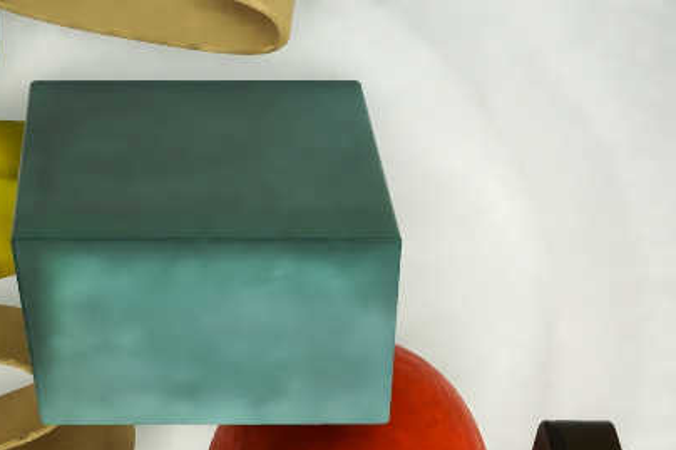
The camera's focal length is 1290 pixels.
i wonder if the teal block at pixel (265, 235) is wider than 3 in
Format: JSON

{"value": false}

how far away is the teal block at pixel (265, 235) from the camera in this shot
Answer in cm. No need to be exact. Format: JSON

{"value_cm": 14}

